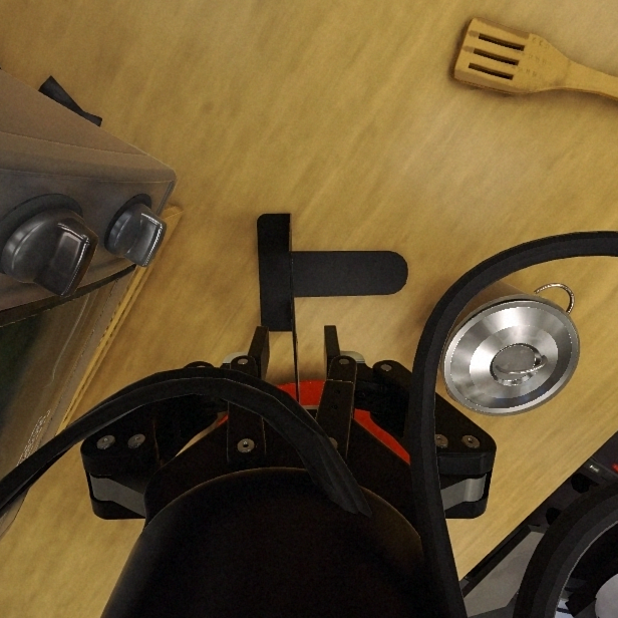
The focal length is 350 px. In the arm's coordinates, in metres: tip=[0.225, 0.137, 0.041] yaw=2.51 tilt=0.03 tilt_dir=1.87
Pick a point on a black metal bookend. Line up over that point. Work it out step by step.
Black metal bookend: pixel (346, 273)
Going straight down, the gripper lands at: (297, 272)
Gap right in the image ≈ 0.048 m
Gap up in the image ≈ -0.001 m
Image right, in the arm's axes = (cos(yaw), sin(yaw)) = (cos(2.51), sin(2.51)) = (-0.807, 0.590)
Image up, in the arm's axes = (-sin(yaw), cos(yaw)) = (-0.590, -0.807)
Move = gap right × image right + gap up × image up = 0.048 × (-0.807, 0.590) + (-0.001) × (-0.590, -0.807) = (-0.038, 0.029) m
Goal = tip + move = (0.225, 0.137) + (-0.038, 0.029) = (0.187, 0.166) m
Distance to move = √((-0.038)² + 0.029²) = 0.048 m
Lined up already (within 0.02 m)? 0.048 ≥ 0.02, so no
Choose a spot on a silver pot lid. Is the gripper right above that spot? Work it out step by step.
Silver pot lid: pixel (507, 350)
Going straight down, the gripper lands at: (297, 272)
Gap right in the image ≈ 0.180 m
Gap up in the image ≈ -0.052 m
Image right, in the arm's axes = (cos(yaw), sin(yaw)) = (cos(2.51), sin(2.51)) = (-0.807, 0.590)
Image up, in the arm's axes = (-sin(yaw), cos(yaw)) = (-0.590, -0.807)
Move = gap right × image right + gap up × image up = 0.180 × (-0.807, 0.590) + (-0.052) × (-0.590, -0.807) = (-0.115, 0.148) m
Goal = tip + move = (0.225, 0.137) + (-0.115, 0.148) = (0.110, 0.285) m
Distance to move = √((-0.115)² + 0.148²) = 0.187 m
Lined up (within 0.02 m)? 0.187 ≥ 0.02, so no
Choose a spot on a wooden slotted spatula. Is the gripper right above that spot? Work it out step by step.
Wooden slotted spatula: pixel (541, 65)
Going straight down, the gripper lands at: (297, 272)
Gap right in the image ≈ 0.199 m
Gap up in the image ≈ 0.179 m
Image right, in the arm's axes = (cos(yaw), sin(yaw)) = (cos(2.51), sin(2.51)) = (-0.807, 0.590)
Image up, in the arm's axes = (-sin(yaw), cos(yaw)) = (-0.590, -0.807)
Move = gap right × image right + gap up × image up = 0.199 × (-0.807, 0.590) + 0.179 × (-0.590, -0.807) = (-0.266, -0.027) m
Goal = tip + move = (0.225, 0.137) + (-0.266, -0.027) = (-0.041, 0.110) m
Distance to move = √((-0.266)² + (-0.027)²) = 0.267 m
Lined up (within 0.02 m)? 0.267 ≥ 0.02, so no
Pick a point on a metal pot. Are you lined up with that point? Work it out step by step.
Metal pot: pixel (490, 297)
Going straight down, the gripper lands at: (297, 272)
Gap right in the image ≈ 0.168 m
Gap up in the image ≈ -0.010 m
Image right, in the arm's axes = (cos(yaw), sin(yaw)) = (cos(2.51), sin(2.51)) = (-0.807, 0.590)
Image up, in the arm's axes = (-sin(yaw), cos(yaw)) = (-0.590, -0.807)
Move = gap right × image right + gap up × image up = 0.168 × (-0.807, 0.590) + (-0.010) × (-0.590, -0.807) = (-0.130, 0.107) m
Goal = tip + move = (0.225, 0.137) + (-0.130, 0.107) = (0.095, 0.244) m
Distance to move = √((-0.130)² + 0.107²) = 0.168 m
Lined up (within 0.02 m)? 0.168 ≥ 0.02, so no
